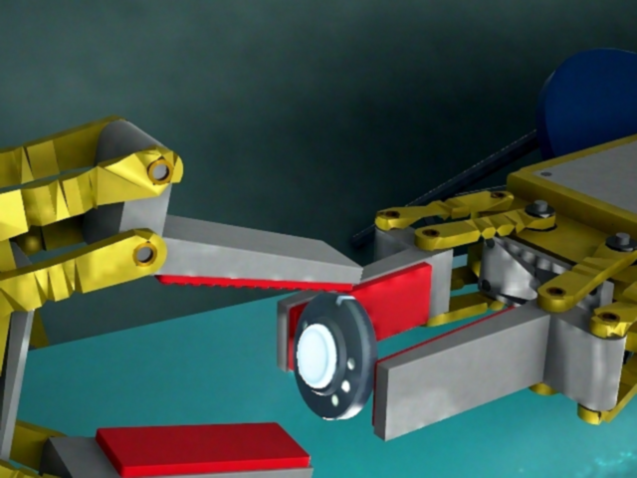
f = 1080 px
hey which is further back, the surface at 111,19 or the surface at 502,154
[a] the surface at 502,154
[b] the surface at 111,19
Answer: b
The surface at 5,310 and the surface at 262,123: which of them is farther from the lens?
[a] the surface at 5,310
[b] the surface at 262,123
Answer: b
Quick one: depth of the surface at 137,299?
[a] 207 cm
[b] 99 cm
[c] 143 cm
Answer: c
Please tell me the depth of the surface at 287,82 as seen from the camera.
[a] 173 cm
[b] 80 cm
Answer: a
distance from camera to the surface at 256,266?
[a] 27 cm
[b] 14 cm
Answer: a
How long would a straight line from the surface at 256,266 to the surface at 262,123 be?
[a] 141 cm
[b] 100 cm
[c] 71 cm
Answer: a
From the surface at 137,299, how far is the surface at 111,19?
[a] 75 cm
[b] 18 cm
[c] 29 cm
[d] 47 cm
Answer: d
